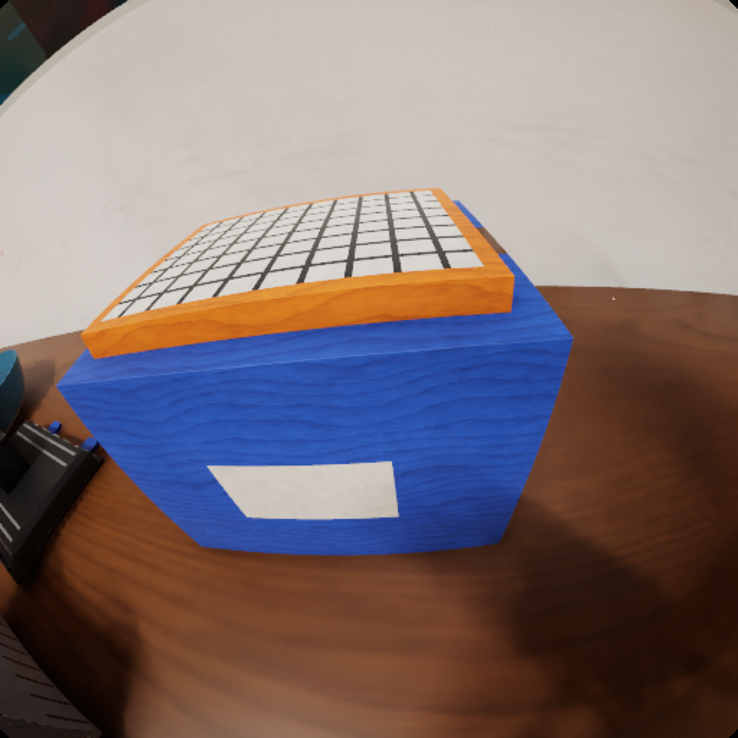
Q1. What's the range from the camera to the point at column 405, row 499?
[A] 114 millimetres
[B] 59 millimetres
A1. A

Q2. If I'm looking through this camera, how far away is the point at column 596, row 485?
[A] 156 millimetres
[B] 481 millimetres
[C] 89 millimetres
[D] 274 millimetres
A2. A

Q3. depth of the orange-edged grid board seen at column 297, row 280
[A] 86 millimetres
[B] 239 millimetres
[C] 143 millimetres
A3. A

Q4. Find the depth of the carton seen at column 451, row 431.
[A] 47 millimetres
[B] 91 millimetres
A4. B

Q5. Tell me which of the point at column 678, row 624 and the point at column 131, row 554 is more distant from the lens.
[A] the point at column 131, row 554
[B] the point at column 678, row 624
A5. A

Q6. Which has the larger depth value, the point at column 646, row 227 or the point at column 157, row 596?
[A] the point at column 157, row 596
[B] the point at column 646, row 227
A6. B

